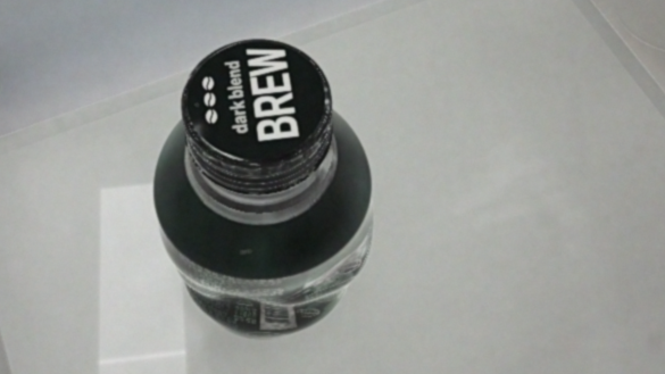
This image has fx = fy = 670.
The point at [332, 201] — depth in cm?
Its depth is about 18.7cm.
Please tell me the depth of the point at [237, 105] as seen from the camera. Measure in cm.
It's 16.0cm away.
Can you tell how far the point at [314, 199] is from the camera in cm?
Close to 18.2cm.
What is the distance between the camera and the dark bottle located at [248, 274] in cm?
Estimated at 18.7cm.
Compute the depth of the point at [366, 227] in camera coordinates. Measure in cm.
It's about 20.9cm away.
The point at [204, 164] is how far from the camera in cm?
I'd say 16.4cm.
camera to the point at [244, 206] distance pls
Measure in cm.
17.6cm, roughly.
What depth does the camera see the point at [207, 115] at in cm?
Maybe 15.9cm.
